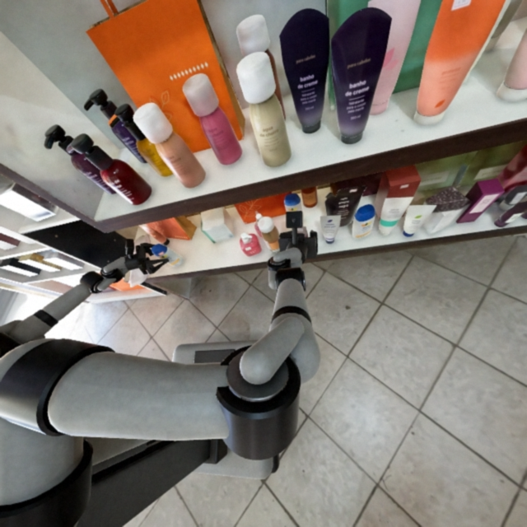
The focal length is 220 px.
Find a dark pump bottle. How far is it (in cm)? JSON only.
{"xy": [100, 98], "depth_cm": 48.0}
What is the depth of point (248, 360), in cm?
20.4
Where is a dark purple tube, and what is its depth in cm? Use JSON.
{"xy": [361, 69], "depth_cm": 33.2}
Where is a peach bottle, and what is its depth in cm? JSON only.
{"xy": [142, 117], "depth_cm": 37.7}
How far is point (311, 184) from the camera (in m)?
0.479
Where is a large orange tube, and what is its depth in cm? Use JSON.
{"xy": [446, 48], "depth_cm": 31.2}
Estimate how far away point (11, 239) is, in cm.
88.4
